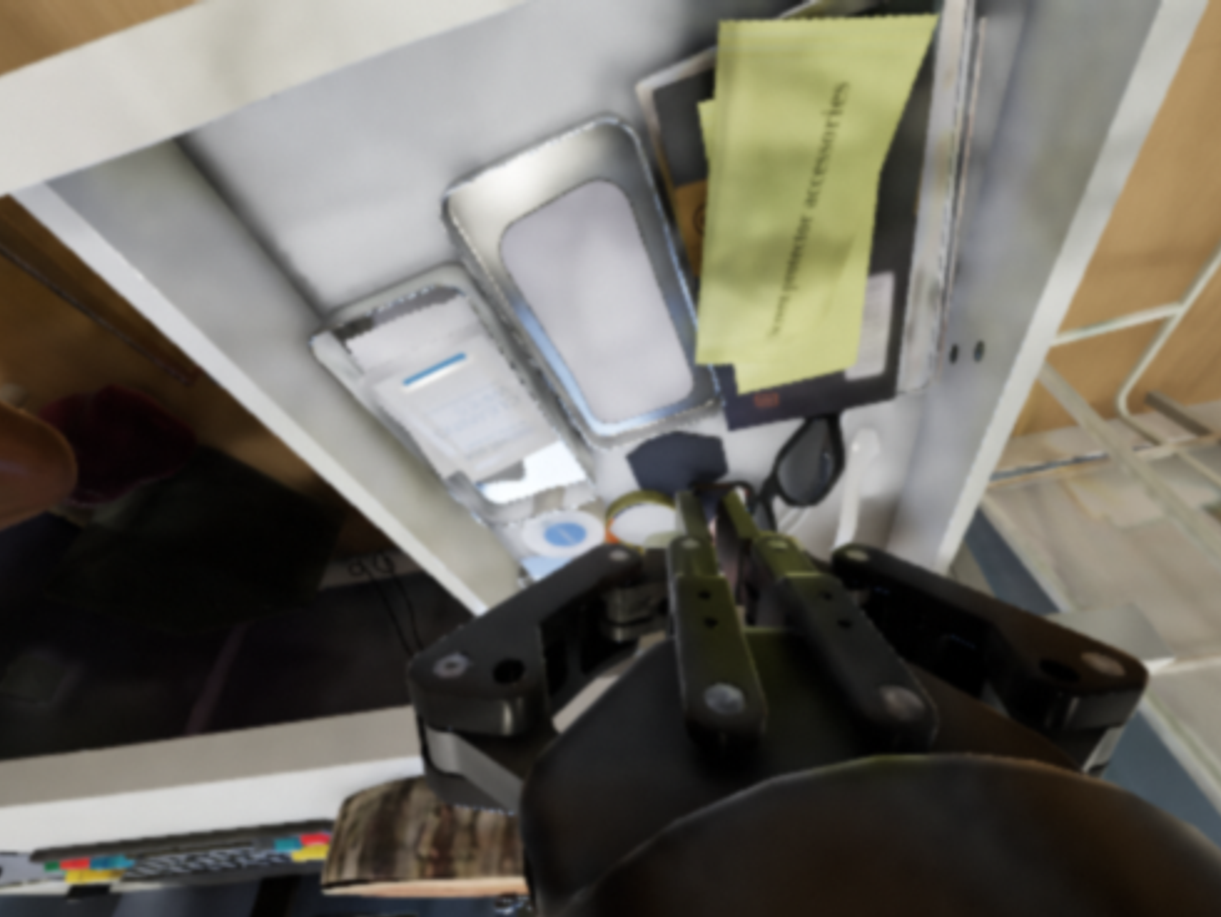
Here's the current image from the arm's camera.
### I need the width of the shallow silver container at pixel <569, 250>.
84 mm.

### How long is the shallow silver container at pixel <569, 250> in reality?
155 mm.

